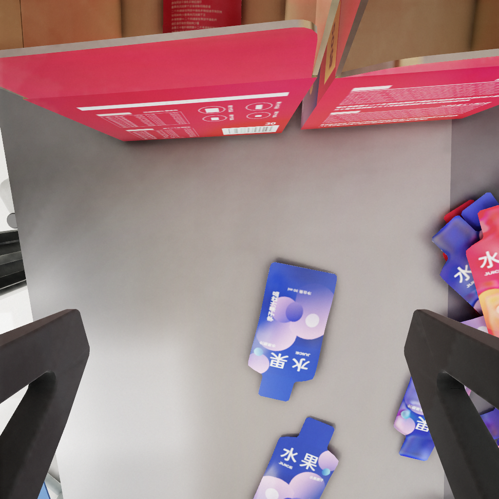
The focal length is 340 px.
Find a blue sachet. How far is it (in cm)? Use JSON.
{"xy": [285, 298], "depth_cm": 31.6}
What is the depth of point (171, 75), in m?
0.154
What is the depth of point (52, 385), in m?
0.072
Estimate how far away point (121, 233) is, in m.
0.315
